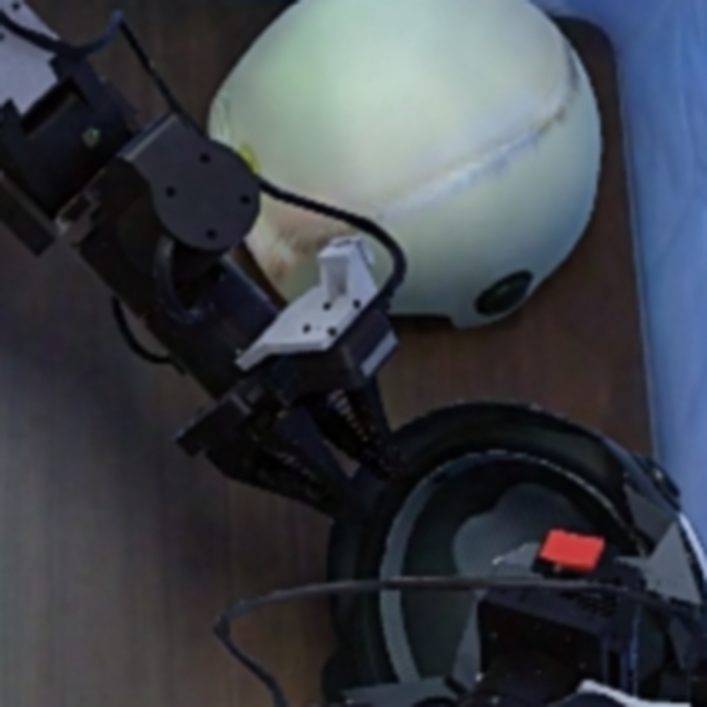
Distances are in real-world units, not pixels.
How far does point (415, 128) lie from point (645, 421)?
0.883 ft

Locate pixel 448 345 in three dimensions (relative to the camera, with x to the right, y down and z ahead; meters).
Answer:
(0.061, -0.005, 1.517)

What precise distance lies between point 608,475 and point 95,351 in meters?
0.345

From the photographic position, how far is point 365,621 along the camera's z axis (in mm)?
1368

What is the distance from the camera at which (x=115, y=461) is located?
1433mm

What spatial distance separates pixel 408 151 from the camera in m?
1.395

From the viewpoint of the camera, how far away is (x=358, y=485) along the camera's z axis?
1.366 meters

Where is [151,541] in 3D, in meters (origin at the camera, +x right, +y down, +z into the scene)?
(-0.121, 0.113, 1.420)

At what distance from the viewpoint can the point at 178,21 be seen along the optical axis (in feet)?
5.119

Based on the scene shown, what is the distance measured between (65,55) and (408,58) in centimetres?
27.1

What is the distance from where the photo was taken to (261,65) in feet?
4.760

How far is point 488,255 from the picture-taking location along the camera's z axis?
1448 millimetres

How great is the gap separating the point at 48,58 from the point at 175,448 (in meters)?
0.330

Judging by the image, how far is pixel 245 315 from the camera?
122.1cm

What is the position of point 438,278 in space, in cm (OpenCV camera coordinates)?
(5.2, -4.6, 145.0)

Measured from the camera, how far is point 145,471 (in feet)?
4.710
